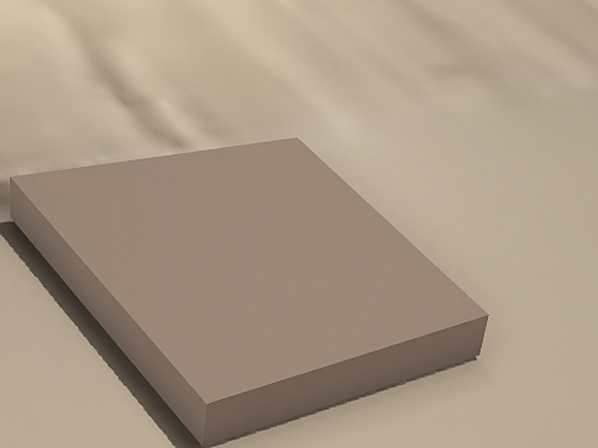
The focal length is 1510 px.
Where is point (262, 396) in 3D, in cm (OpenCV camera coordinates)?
(-0.5, 2.4, 21.1)

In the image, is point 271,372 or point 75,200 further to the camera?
point 75,200

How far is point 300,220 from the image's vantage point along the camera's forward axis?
0.245 m

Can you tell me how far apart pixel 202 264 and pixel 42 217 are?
28 millimetres

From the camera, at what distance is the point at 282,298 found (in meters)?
0.227

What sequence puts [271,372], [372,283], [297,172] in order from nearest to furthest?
[271,372], [372,283], [297,172]

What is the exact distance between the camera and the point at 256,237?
0.787 ft

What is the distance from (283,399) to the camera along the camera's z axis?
214 mm

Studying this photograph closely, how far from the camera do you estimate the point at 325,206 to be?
24.9 centimetres

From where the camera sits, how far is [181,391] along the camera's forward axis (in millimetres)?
212

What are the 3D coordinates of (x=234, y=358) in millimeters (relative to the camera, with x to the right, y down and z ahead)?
(-9, 19, 215)

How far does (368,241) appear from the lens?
0.242m

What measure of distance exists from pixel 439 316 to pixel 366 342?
14 mm

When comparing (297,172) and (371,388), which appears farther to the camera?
(297,172)

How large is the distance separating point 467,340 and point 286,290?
0.029m

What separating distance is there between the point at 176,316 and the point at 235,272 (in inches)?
0.58

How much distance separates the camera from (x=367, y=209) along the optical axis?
25.0 cm
